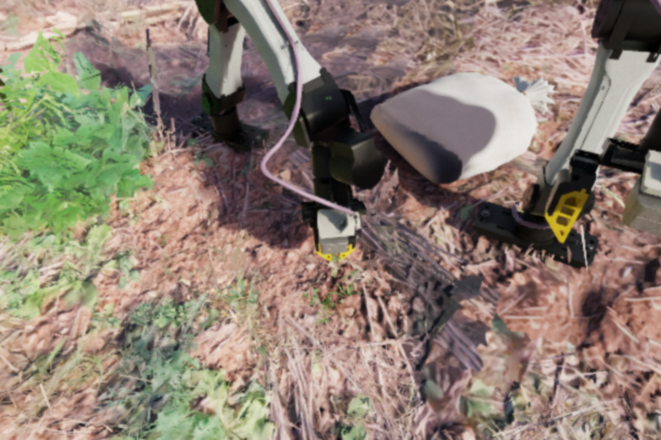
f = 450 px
**What is the maximum extent of the white bag?**
39 centimetres.

